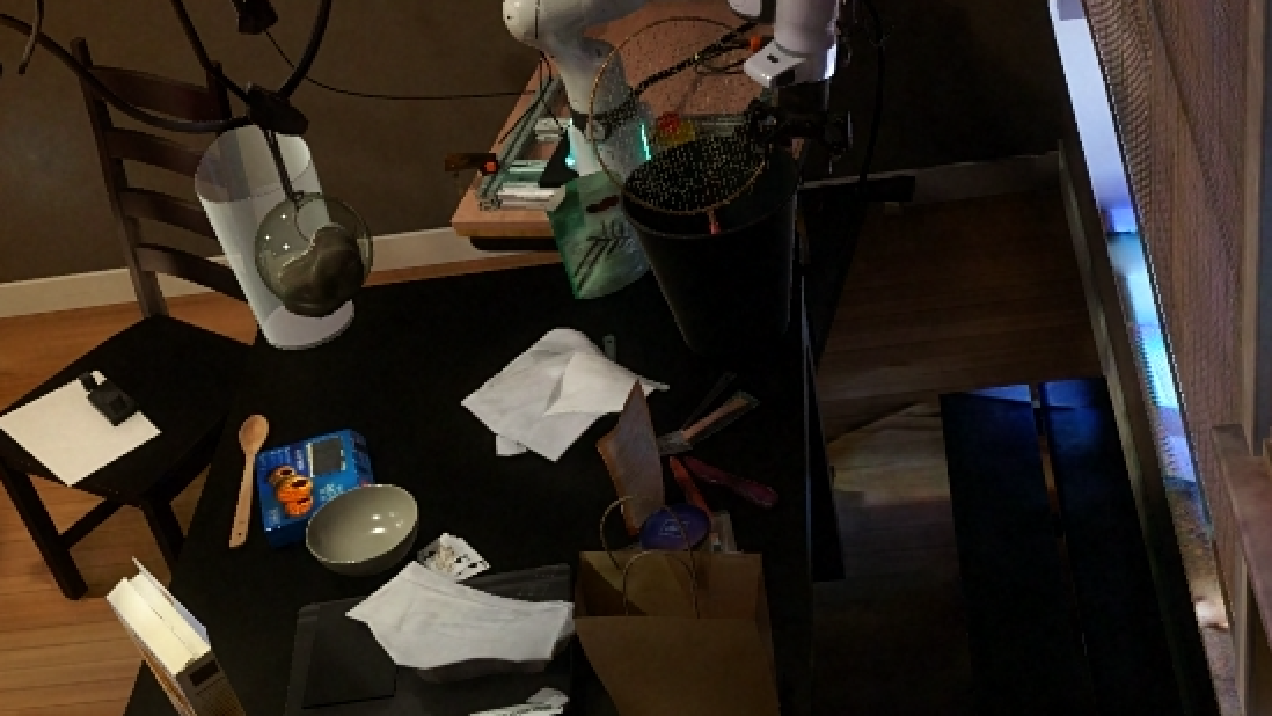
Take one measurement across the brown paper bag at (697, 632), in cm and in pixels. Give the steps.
Actual span ~ 21.9 cm
Endpoints: (581, 647), (768, 624)
Apparent span = sqrt((768 - 581)**2 + (647 - 624)**2) = 188 px
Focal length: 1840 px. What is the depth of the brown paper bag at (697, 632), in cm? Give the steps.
Depth = focal length * actual span / apparent span = 1840 * 21.9 / 188 = 214.3 cm
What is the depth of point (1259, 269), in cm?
199.8
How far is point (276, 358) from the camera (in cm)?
311.4
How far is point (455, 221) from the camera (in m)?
3.378
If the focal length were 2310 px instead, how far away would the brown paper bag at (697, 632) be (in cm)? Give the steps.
Depth = focal length * actual span / apparent span = 2310 * 21.9 / 188 = 269.1 cm
